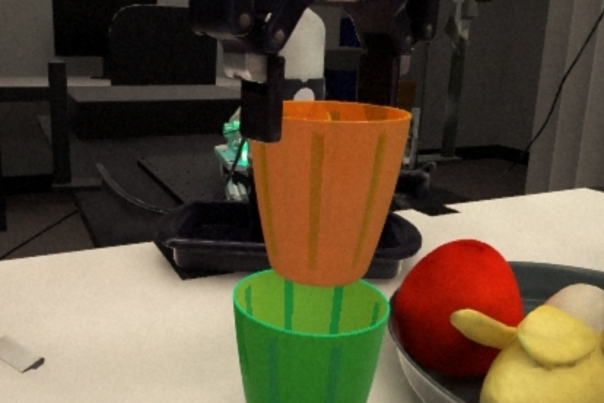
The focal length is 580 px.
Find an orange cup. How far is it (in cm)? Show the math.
Pixel: (355, 148)
Edge pixels: (254, 177), (389, 204)
Apparent size = √((389 - 254)² + (204 - 177)²) = 138 px
Actual size ≈ 6.4 cm
Depth = focal length × actual size / apparent size = 580 × 6.4 / 138 = 26.9 cm
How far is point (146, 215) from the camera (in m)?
0.83
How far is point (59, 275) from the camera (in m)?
0.52
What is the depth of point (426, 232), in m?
0.66
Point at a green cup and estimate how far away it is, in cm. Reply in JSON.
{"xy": [336, 332], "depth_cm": 32.3}
